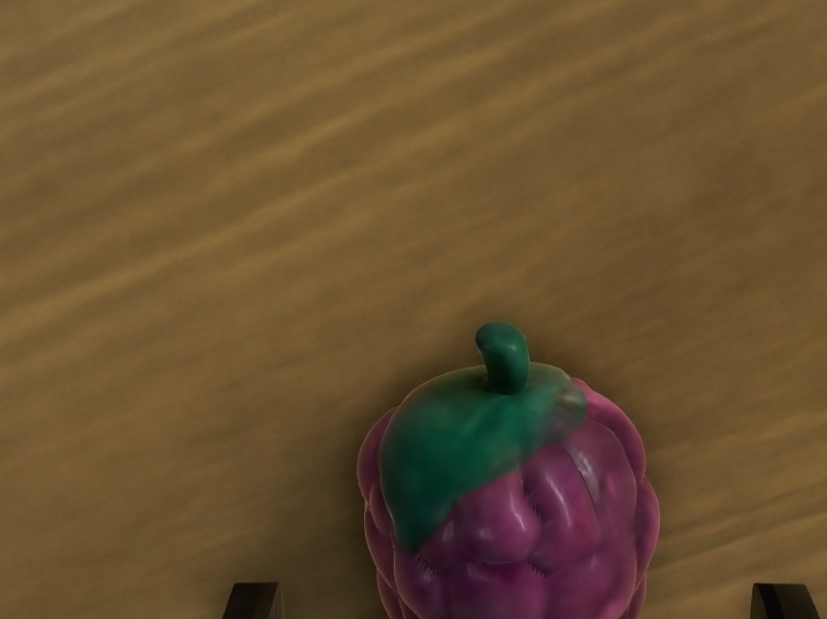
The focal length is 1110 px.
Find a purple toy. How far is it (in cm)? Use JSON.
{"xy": [522, 502], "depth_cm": 14.5}
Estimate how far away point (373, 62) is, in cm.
17.6
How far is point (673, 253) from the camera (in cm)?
18.5
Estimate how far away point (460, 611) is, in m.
0.15
